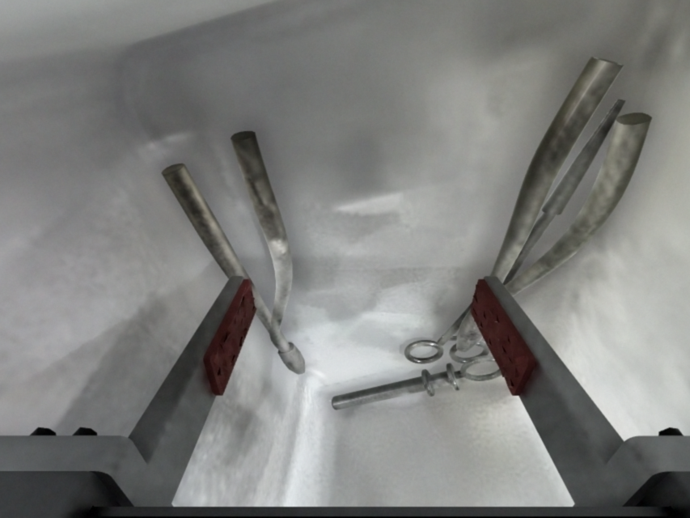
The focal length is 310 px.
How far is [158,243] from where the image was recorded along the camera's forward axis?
11.3 centimetres

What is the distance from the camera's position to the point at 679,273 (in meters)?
0.100

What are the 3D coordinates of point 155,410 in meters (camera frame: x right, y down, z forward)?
(-0.044, 0.035, 0.074)

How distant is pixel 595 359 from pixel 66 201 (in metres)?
0.221

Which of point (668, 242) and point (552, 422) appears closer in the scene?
point (552, 422)

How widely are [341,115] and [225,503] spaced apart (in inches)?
6.38

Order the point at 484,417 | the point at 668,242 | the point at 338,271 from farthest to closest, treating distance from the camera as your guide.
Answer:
the point at 484,417 → the point at 338,271 → the point at 668,242

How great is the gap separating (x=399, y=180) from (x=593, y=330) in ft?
0.405

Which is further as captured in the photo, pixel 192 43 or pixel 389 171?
pixel 389 171

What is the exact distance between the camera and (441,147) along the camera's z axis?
113 millimetres

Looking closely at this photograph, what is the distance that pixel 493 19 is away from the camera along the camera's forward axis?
88 mm

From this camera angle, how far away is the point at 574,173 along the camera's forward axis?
4.41 inches

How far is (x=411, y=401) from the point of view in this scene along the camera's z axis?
0.789ft

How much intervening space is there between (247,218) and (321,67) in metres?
0.067

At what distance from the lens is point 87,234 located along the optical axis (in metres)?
0.090

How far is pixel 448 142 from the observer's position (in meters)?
0.112

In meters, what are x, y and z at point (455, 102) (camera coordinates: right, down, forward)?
(0.037, -0.052, 0.103)
